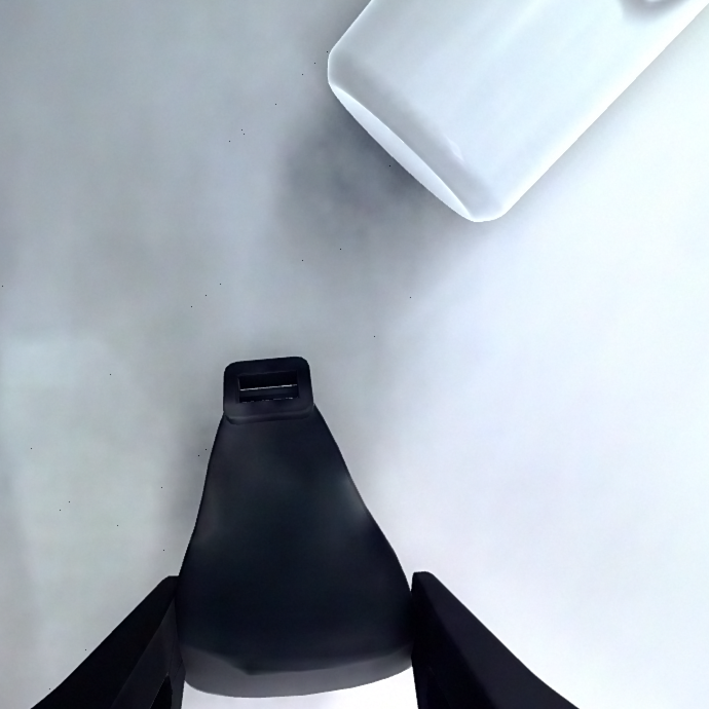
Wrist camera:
Quick one: depth of point x=282, y=236?
Depth: 11.1 centimetres.
Tell me the distance from the viewpoint to point x=608, y=518.
Roughly 13.7 centimetres from the viewpoint.
Where along the depth axis is point x=103, y=622, counting from the camera?
Close to 13.3 centimetres.
Note to self: check how much farther point x=251, y=239 is from the camera than point x=464, y=150.
Roughly 3.5 centimetres.
In this picture, how far from the camera is point x=564, y=68?
About 7.4 centimetres.
Point x=564, y=68 from point x=464, y=150, distance?
Just about 1.5 centimetres.
Next, the distance between point x=251, y=239 and point x=103, y=622.
Somewhere around 9.3 centimetres.
